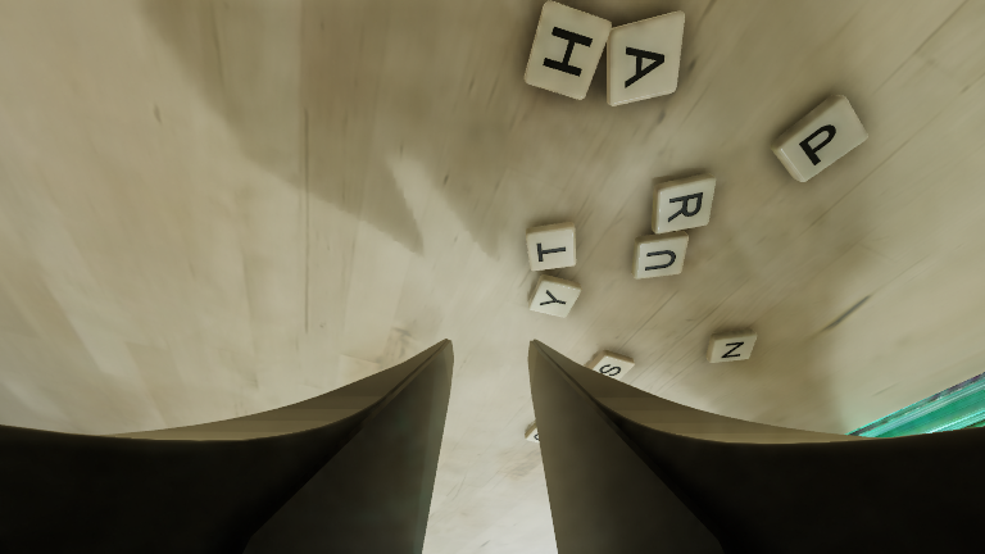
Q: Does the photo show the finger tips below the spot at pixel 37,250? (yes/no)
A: yes
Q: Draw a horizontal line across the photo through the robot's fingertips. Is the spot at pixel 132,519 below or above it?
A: below
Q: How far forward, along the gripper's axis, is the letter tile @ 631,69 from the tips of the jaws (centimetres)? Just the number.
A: 3.5
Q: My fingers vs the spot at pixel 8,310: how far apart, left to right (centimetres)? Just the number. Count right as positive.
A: -25.8
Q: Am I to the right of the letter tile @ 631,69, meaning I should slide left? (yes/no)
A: no
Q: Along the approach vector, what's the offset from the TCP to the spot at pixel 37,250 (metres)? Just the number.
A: 0.046
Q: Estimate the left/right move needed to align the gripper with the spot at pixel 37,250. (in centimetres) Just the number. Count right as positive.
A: -20.6
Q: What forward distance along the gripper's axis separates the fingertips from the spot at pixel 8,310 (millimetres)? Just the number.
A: 46
